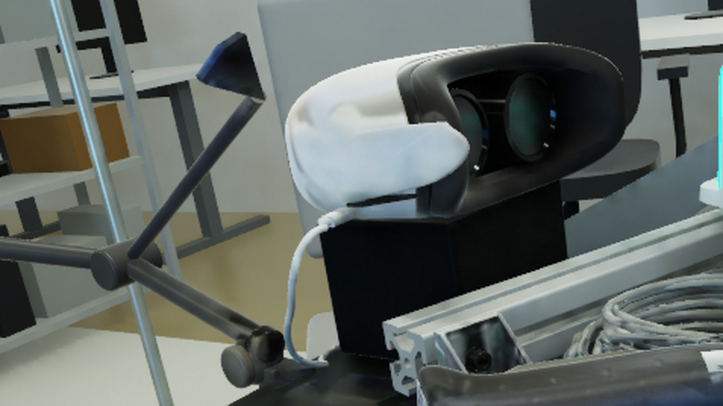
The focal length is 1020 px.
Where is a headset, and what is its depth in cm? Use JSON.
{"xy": [406, 164], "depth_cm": 52.1}
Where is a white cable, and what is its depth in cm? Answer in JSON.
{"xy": [326, 353], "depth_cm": 65.1}
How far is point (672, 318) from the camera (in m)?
0.577
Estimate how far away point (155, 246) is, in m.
0.762
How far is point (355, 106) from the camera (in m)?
0.536
